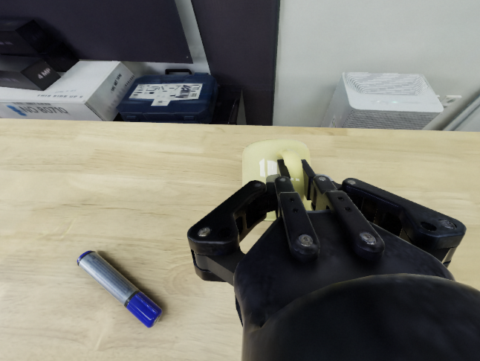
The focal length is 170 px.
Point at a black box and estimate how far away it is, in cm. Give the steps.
Location: (4, 66)
Edges: (16, 88), (19, 56)
Apparent size = √((19 − 16)² + (88 − 56)²) = 32 px
Real size ≈ 11.5 cm
Distance = focal length × real size ÷ apparent size = 170 × 11.5 ÷ 32 = 61.1 cm
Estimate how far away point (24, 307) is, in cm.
20.8
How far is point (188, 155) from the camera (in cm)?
31.8
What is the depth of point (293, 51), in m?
0.767
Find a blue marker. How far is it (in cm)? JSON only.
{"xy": [95, 269], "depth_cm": 21.1}
